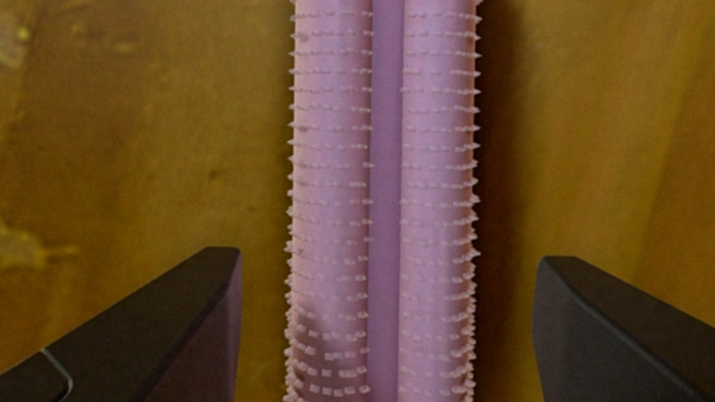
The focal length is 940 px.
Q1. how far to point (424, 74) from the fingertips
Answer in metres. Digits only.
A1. 0.028

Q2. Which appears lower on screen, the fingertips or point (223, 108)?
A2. the fingertips

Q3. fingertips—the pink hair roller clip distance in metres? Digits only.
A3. 0.013

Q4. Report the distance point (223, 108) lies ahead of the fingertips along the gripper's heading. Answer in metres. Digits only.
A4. 0.037

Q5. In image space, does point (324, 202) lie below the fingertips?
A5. no

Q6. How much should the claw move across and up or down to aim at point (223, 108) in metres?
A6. left by 0.023, up by 0.011

